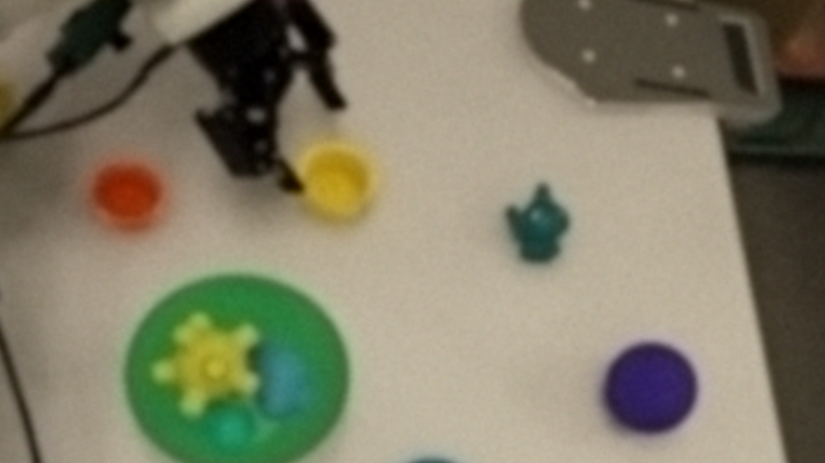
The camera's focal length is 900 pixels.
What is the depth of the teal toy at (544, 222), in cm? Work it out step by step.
True size ≈ 5.1 cm
Edge pixels: (517, 241), (563, 209)
Apparent size = sqrt((563 - 517)^2 + (241 - 209)^2) = 56 px
Distance from the camera = focal length * true size / apparent size = 900 * 5.1 / 56 = 82.0 cm
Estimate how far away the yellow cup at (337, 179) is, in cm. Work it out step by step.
True size ≈ 6.8 cm
Edge pixels: (337, 143), (337, 222)
Apparent size = 222 - 143 = 79 px
Distance from the camera = focal length * true size / apparent size = 900 * 6.8 / 79 = 77.5 cm
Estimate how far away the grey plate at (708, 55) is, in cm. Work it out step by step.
True size ≈ 29.5 cm
Edge pixels: (514, 16), (777, 96)
Apparent size = sqrt((777 - 514)^2 + (96 - 16)^2) = 275 px
Distance from the camera = focal length * true size / apparent size = 900 * 29.5 / 275 = 96.5 cm
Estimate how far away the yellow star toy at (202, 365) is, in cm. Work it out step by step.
True size ≈ 6.5 cm
Edge pixels: (155, 365), (246, 365)
Apparent size = 246 - 155 = 91 px
Distance from the camera = focal length * true size / apparent size = 900 * 6.5 / 91 = 64.3 cm
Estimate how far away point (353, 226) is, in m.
0.788
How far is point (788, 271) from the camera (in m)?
1.749
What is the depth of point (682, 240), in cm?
88.3
